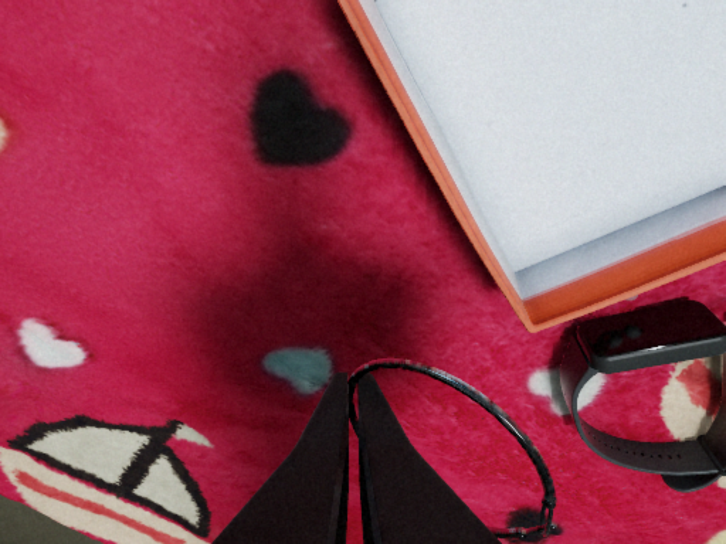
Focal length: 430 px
<question>How far away does the surface at (375, 425) sit from the point where this was shot?</question>
<answer>approximately 78 mm</answer>
<question>Does the black fitness band at (689, 335) lie farther from the camera than the thin dark hoop at (475, 395)? Answer yes or no.</question>
<answer>yes</answer>
<question>What distance is the surface at (40, 133) from the camera at?</question>
<answer>approximately 153 mm</answer>
<question>Is it the surface at (254, 80) or the surface at (311, 367) that's farther from the camera?</question>
<answer>the surface at (311, 367)</answer>
<question>Which one is more in the foreground, the surface at (197, 38) or the surface at (485, 444)?</question>
<answer>the surface at (197, 38)</answer>
